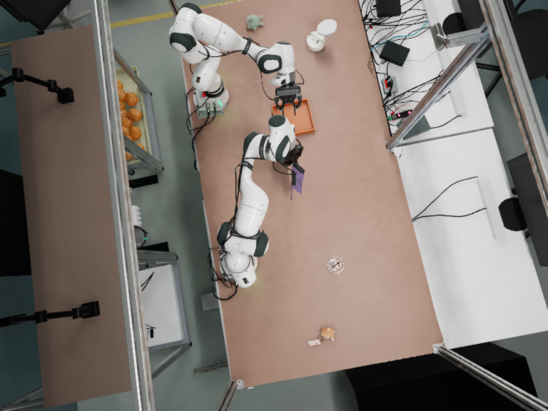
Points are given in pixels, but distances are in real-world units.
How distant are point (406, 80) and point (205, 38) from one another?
1.336 m

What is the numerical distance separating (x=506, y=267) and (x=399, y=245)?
613 millimetres

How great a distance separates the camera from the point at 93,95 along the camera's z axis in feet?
7.001

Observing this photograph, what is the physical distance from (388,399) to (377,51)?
2132 millimetres

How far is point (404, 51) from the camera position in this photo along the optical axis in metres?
2.238

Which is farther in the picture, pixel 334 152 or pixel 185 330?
pixel 185 330

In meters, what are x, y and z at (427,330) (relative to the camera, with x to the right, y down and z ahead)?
(0.866, 0.705, 2.009)

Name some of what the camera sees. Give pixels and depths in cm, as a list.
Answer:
- dark rectangular box (390,53): 224.0 cm

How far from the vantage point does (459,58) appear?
1243 millimetres

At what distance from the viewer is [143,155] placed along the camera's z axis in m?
2.609

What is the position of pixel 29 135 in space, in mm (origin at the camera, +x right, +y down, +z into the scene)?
(-1454, -414, 2113)

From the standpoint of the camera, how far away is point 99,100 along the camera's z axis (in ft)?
6.976

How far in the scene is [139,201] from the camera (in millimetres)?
2968

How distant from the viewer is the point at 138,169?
3011 millimetres

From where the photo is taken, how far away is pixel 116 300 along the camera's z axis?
193.9 cm

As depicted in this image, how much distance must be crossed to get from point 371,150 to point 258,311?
46.51 inches

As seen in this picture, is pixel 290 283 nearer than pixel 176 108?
Yes
